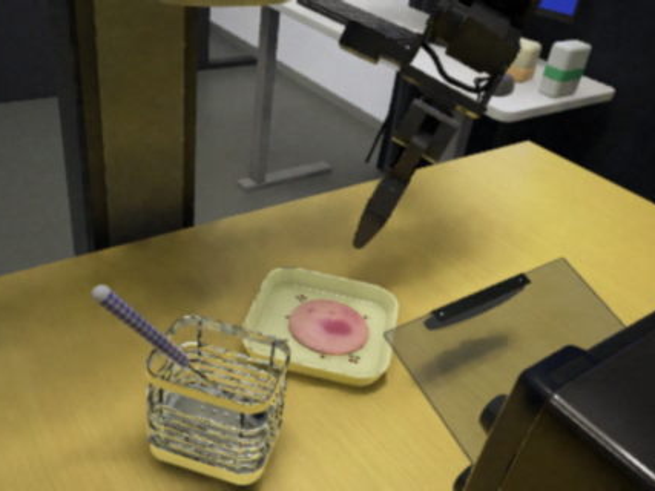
the white square food dish at <290, 292> z distance from camera (centimeters) ... 72.7
the surface at <316, 267> observed depth (centimeters) ... 78.0
estimated depth of the surface at <141, 425> (centimeters) ... 54.8
far object the pink round ham slice at <345, 333> vs the silver wire utensil basket at <195, 439> ... pink round ham slice
farther target (the surface at <528, 135>, the spoon at <144, 333>) ... surface at <528, 135>
the silver wire utensil basket at <195, 439> → the white square food dish at <290, 292> length (centimeters) ... 23.6
